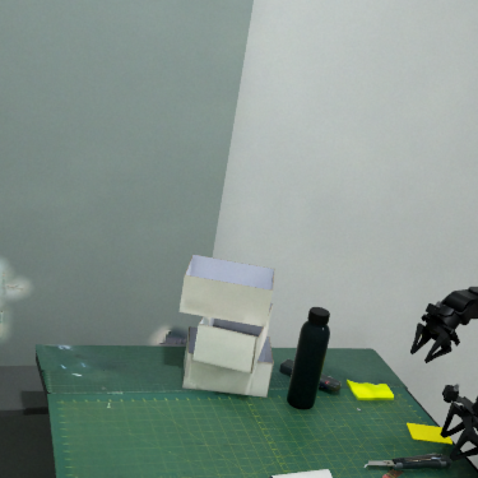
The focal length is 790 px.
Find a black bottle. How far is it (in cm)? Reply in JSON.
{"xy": [304, 370], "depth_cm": 182.9}
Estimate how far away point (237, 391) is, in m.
1.882
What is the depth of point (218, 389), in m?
1.875
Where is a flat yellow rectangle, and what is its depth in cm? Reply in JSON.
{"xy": [416, 430], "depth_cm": 187.1}
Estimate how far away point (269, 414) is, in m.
1.824
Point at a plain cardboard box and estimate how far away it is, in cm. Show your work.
Pixel: (204, 295)
Edges: (183, 282), (271, 298)
Apparent span = sqrt((271 - 183)^2 + (298 - 282)^2) = 89 px
Actual span ≈ 20.2 cm
Distance = focal length * actual span / apparent span = 790 * 20.2 / 89 = 179.3 cm
